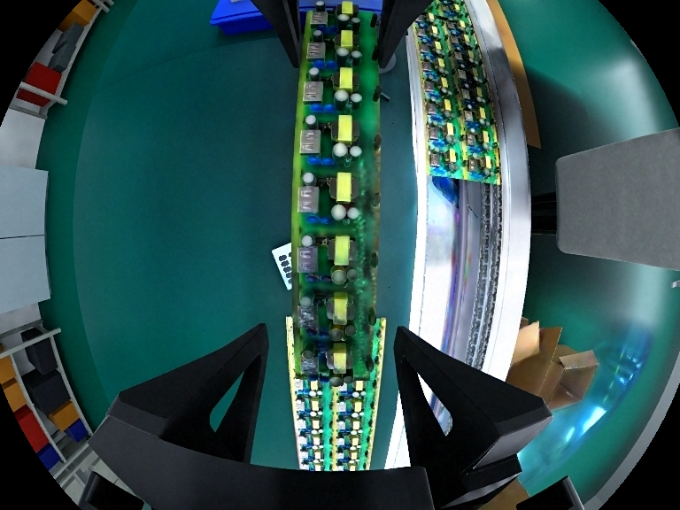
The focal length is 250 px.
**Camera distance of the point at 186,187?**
About 22.4 cm.

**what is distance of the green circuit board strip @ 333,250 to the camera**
About 12.1 cm.

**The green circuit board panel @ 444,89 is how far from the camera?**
About 21.9 cm.

